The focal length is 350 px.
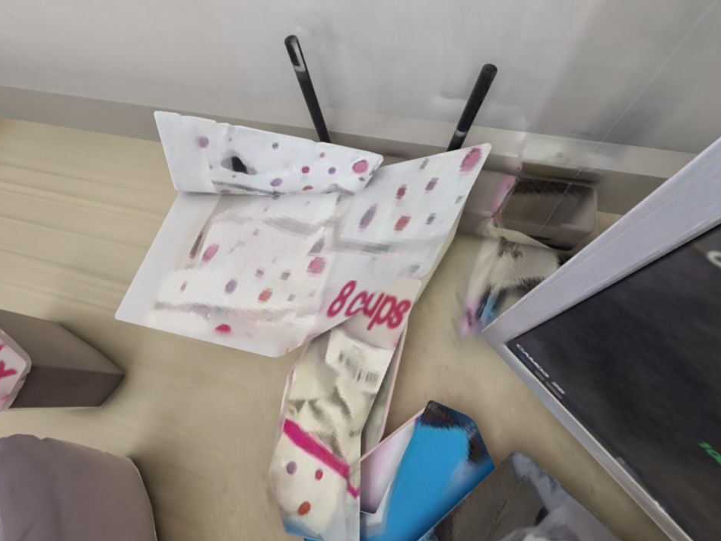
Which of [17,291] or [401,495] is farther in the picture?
[17,291]

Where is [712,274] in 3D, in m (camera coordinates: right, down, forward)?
(0.102, 0.001, 0.099)

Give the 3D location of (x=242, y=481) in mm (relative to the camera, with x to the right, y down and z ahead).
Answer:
(-100, 180, 303)

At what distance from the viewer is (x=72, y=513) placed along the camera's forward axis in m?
0.21

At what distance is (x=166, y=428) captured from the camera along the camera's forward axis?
0.33 meters

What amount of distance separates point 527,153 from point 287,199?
220mm

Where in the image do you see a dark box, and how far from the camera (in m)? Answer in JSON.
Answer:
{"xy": [548, 218], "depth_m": 0.309}

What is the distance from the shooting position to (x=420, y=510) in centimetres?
24.3

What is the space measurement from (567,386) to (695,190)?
0.534ft

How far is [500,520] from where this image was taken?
218 millimetres

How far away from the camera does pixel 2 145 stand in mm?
479

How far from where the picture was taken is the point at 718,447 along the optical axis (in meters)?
0.14

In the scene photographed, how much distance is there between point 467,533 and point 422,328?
158 mm

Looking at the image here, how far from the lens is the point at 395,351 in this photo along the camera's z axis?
0.829ft

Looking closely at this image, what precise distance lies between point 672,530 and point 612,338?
0.15 m

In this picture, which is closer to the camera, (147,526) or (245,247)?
(245,247)

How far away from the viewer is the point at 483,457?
0.25 metres

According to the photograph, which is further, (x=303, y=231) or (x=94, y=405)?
(x=94, y=405)
